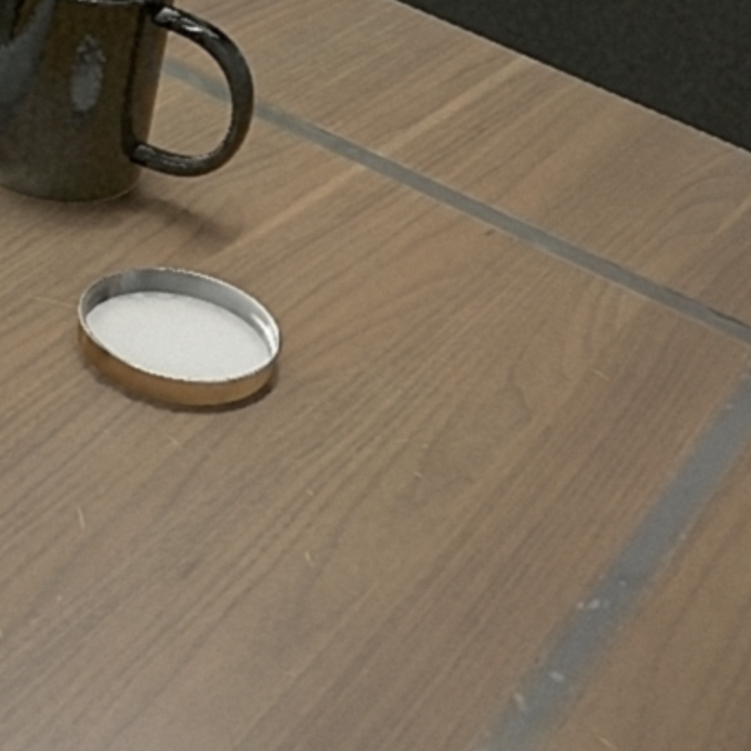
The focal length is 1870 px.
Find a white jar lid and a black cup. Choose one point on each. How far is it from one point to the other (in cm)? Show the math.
White jar lid: pixel (199, 361), depth ≈ 81.3 cm
Black cup: pixel (75, 135), depth ≈ 88.0 cm
Offset across the image ≈ 12.6 cm
Depth offset = 88.0 − 81.3 = 6.7 cm
Distance = √(offset across the image² + depth offset²) = √(12.6² + 6.7²) = 14.3 cm
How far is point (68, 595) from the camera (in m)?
0.675
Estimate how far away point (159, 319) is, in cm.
83.3
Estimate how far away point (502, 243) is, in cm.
96.8
